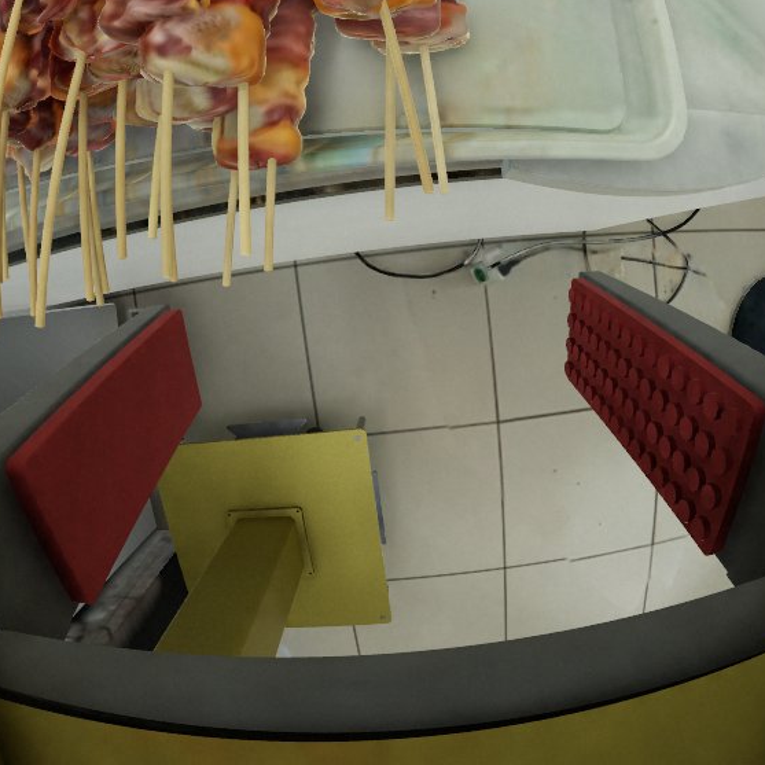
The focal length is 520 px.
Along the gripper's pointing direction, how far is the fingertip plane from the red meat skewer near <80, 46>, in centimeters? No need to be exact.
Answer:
11cm
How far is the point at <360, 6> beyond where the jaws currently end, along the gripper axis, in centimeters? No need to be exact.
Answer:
13cm
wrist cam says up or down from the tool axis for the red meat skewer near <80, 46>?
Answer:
Up
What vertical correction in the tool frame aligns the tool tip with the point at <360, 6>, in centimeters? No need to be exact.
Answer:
11cm up
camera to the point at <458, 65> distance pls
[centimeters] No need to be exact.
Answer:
26cm
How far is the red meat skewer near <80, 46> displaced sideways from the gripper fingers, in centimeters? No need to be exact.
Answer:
13cm to the left
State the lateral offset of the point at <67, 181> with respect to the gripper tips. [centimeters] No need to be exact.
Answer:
20cm to the left
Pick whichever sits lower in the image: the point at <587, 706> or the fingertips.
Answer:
The point at <587, 706>
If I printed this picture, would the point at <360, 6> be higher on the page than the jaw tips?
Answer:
Yes
